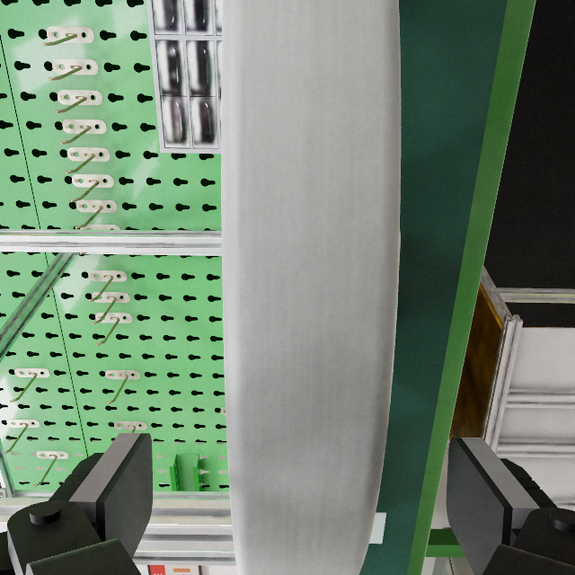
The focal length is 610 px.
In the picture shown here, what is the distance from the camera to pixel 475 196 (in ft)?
1.144

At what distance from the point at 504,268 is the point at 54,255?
928 mm

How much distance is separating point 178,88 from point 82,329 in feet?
2.037

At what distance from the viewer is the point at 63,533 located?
9.9cm

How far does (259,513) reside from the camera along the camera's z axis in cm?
14.4

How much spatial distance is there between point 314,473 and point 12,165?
113.4 cm

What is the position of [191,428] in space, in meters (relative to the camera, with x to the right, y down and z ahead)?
(-0.223, 0.328, 1.435)

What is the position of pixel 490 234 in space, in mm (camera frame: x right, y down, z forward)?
(421, -111, 1272)

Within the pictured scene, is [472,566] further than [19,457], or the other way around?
[19,457]

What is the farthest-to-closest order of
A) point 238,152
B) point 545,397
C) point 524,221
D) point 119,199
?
point 524,221 > point 119,199 > point 545,397 > point 238,152

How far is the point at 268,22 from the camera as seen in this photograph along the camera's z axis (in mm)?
119

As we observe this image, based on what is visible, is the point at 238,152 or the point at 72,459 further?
the point at 72,459

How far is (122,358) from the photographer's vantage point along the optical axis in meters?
1.335

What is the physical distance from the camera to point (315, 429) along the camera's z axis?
130 millimetres

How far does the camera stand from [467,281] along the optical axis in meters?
0.377

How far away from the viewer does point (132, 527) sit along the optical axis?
132mm

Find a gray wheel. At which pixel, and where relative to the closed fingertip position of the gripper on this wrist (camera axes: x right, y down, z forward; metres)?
(300, 371), offset (0.000, -0.028, -0.026)

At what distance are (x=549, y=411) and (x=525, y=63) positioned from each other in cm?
61.6
